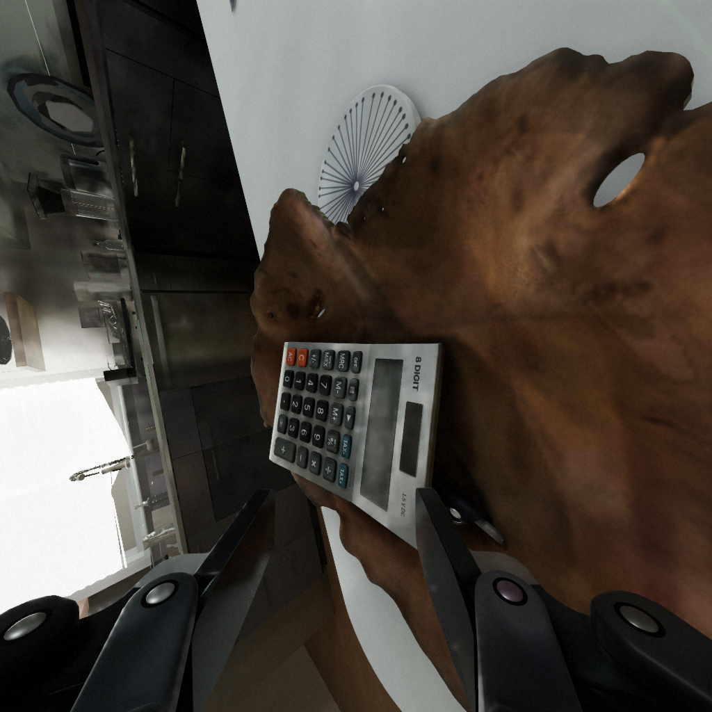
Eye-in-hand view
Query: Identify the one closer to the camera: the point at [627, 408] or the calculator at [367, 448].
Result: the point at [627, 408]
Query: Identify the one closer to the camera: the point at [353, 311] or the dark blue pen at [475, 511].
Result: the dark blue pen at [475, 511]
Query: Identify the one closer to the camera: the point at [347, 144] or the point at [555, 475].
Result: the point at [555, 475]
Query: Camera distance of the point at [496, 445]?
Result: 12.0 centimetres
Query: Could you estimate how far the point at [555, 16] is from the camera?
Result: 9.6 centimetres
